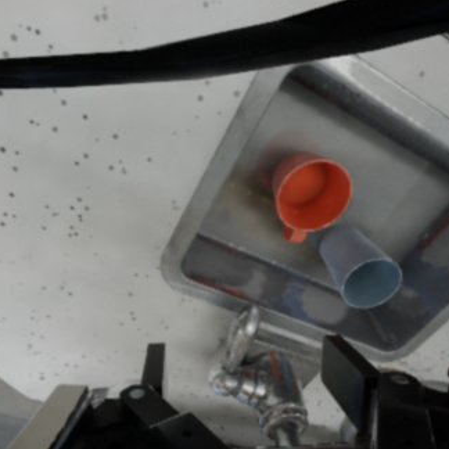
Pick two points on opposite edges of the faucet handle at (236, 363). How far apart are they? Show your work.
Real span ≈ 7.3 cm
Edges: (226, 396), (256, 304)
Apparent span = √((256 − 226)² + (396 − 304)²) = 97 px
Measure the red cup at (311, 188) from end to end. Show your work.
Real span ≈ 6.1 cm
Edges: (301, 151), (323, 227)
Apparent span = √((323 − 301)² + (227 − 151)²) = 79 px
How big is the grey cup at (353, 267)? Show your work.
Real span ≈ 7.6 cm
Edges: (321, 240), (389, 298)
Apparent span = √((389 − 321)² + (298 − 240)²) = 89 px
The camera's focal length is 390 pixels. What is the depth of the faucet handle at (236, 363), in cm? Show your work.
Distance from the camera = focal length × real span / apparent span = 390 × 7.3 / 97 = 29.4 cm
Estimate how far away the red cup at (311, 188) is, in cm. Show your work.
Distance from the camera = focal length × real span / apparent span = 390 × 6.1 / 79 = 30.1 cm
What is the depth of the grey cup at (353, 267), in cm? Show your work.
Distance from the camera = focal length × real span / apparent span = 390 × 7.6 / 89 = 33.3 cm
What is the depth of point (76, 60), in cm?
5.0
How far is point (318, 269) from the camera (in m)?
0.379
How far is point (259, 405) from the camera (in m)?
0.293
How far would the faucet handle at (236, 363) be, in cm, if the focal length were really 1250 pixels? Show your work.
Distance from the camera = focal length × real span / apparent span = 1250 × 7.3 / 97 = 94.1 cm
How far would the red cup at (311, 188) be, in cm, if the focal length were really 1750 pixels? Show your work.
Distance from the camera = focal length × real span / apparent span = 1750 × 6.1 / 79 = 135.1 cm
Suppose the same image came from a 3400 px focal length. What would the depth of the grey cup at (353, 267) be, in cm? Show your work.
Distance from the camera = focal length × real span / apparent span = 3400 × 7.6 / 89 = 290.3 cm
